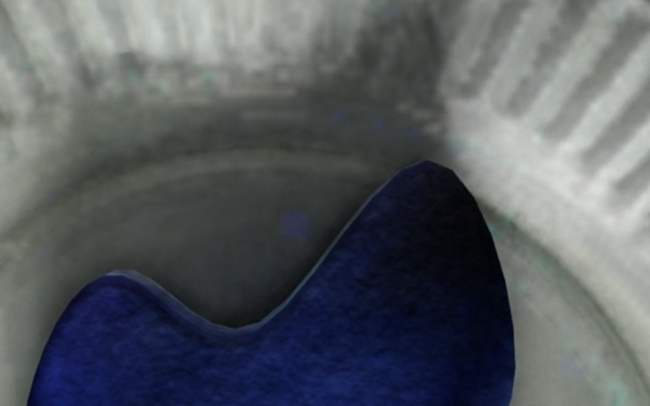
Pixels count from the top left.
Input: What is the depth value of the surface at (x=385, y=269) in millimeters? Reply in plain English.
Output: I'd say 163 mm.
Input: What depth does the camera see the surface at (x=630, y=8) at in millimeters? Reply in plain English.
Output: I'd estimate 176 mm.
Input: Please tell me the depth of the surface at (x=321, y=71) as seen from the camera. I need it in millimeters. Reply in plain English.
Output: Roughly 186 mm from the viewpoint.
